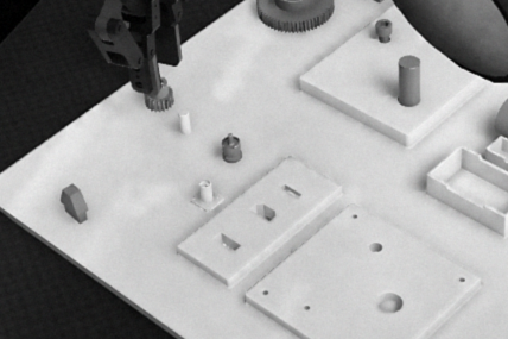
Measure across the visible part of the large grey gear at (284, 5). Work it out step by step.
Real size ≈ 6.1 cm
Edge pixels: (257, 8), (333, 1)
Size in pixels = √((333 - 257)² + (8 - 1)²) = 76 px
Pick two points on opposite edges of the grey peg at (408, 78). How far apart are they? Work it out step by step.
Real size ≈ 4.0 cm
Edge pixels: (408, 54), (408, 106)
Size in pixels = 106 - 54 = 52 px
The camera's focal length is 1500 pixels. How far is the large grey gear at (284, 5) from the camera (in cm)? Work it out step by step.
Depth = focal length · real size / size in pixels = 1500 · 6.1 / 76 = 120.4 cm
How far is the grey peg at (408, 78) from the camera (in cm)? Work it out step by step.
Depth = focal length · real size / size in pixels = 1500 · 4.0 / 52 = 115.4 cm
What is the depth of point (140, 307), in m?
1.003
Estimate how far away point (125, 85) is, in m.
1.181
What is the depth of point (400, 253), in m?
1.000
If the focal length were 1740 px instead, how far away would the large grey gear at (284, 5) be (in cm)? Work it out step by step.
Depth = focal length · real size / size in pixels = 1740 · 6.1 / 76 = 139.7 cm
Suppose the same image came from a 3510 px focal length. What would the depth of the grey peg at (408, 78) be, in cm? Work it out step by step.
Depth = focal length · real size / size in pixels = 3510 · 4.0 / 52 = 270.0 cm
